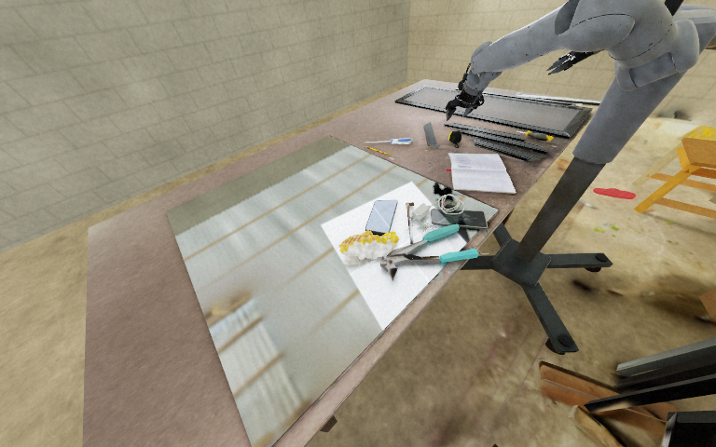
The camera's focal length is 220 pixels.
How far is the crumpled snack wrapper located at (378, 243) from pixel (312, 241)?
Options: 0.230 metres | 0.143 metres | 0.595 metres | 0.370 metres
0.230 metres
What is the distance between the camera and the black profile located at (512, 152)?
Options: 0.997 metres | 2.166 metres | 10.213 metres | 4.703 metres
0.997 metres
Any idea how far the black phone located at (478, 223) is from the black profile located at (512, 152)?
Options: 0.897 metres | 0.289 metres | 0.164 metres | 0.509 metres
0.509 metres
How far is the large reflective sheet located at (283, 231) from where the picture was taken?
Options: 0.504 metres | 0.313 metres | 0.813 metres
0.813 metres
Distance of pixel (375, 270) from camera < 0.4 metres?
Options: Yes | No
No
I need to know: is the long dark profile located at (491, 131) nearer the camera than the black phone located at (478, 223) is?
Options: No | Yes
No
